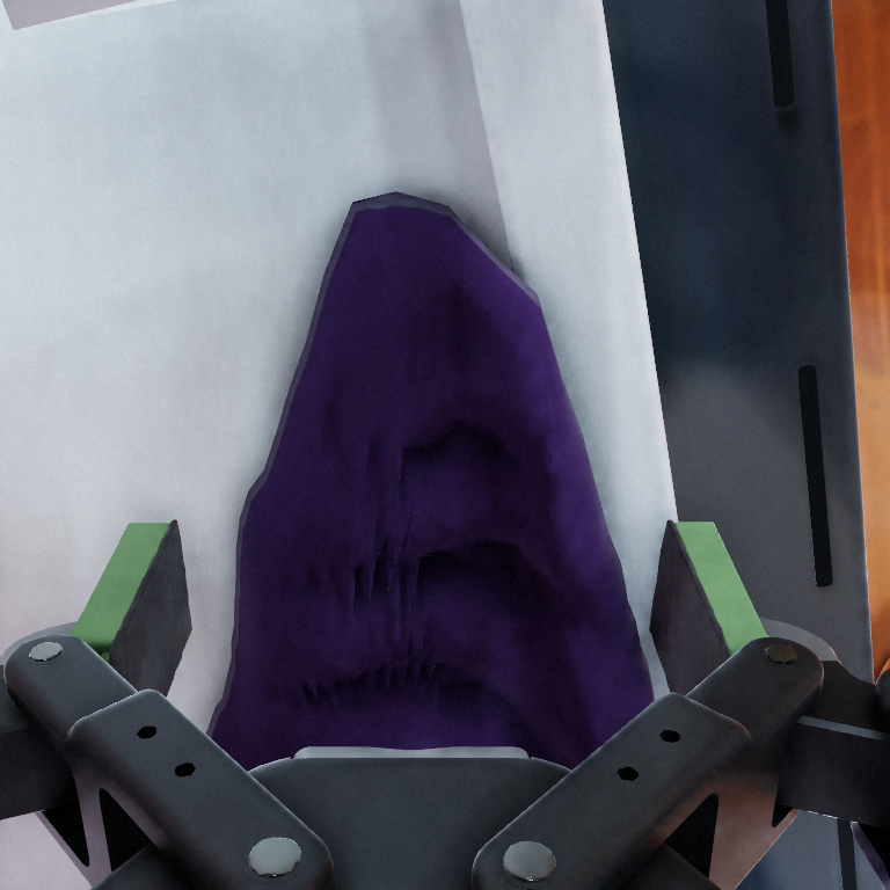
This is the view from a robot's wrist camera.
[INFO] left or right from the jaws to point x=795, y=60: right
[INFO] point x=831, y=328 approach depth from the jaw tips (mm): 27
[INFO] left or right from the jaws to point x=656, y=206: right
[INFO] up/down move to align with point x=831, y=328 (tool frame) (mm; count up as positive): 34
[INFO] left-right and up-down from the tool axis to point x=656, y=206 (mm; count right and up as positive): [46, 60]
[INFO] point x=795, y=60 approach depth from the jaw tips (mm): 26
